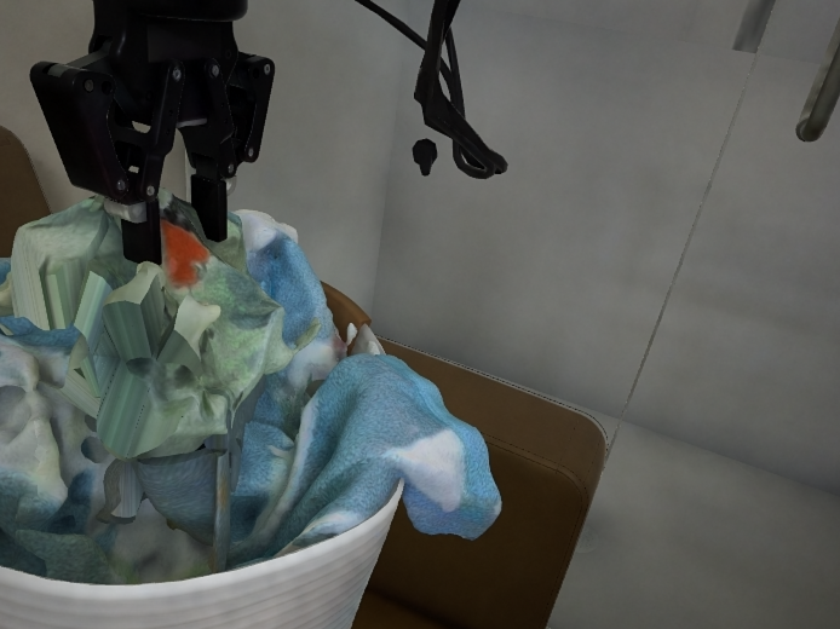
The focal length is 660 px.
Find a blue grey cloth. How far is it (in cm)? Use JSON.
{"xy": [168, 483], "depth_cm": 33.9}
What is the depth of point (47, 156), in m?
0.851
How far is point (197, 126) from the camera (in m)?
0.362
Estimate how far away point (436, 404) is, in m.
0.411
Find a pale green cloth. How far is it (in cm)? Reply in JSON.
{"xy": [161, 386], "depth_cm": 34.8}
